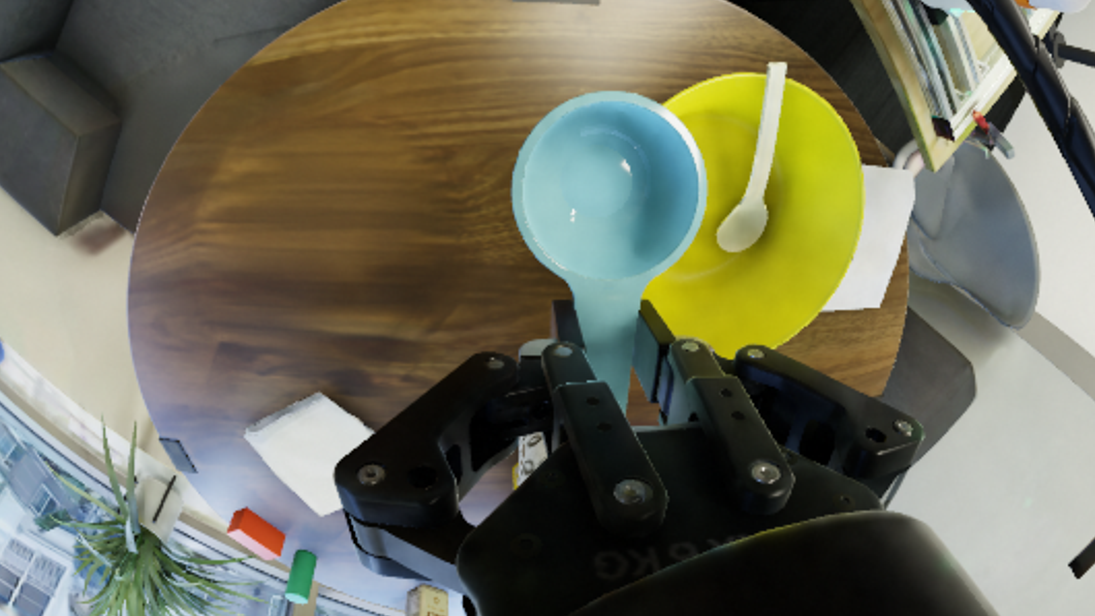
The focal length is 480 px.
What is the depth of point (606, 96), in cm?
13.7
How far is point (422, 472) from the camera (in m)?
0.08
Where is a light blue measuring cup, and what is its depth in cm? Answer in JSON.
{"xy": [604, 240], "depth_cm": 17.7}
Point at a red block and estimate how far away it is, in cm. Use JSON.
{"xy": [253, 534], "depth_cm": 39.5}
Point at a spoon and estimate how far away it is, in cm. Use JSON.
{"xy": [748, 222], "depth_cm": 29.7}
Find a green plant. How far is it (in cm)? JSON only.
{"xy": [151, 519], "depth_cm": 56.2}
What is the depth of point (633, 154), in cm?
17.1
